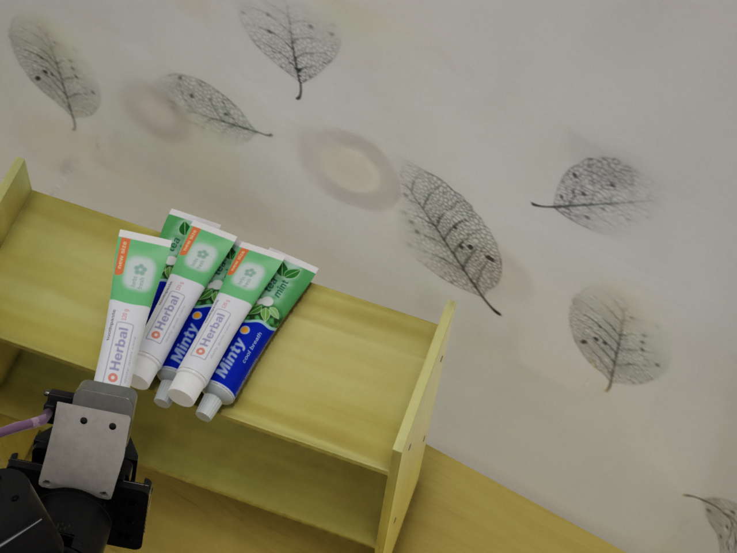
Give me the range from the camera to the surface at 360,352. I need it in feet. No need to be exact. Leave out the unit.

4

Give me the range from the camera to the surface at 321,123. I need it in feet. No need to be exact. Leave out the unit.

4

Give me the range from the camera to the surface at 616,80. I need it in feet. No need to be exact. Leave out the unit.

4

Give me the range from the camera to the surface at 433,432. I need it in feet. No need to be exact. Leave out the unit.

5

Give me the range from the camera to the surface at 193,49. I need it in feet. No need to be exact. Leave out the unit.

4

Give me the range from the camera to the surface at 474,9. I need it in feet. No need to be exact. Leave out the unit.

4

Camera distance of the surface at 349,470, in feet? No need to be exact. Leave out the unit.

5

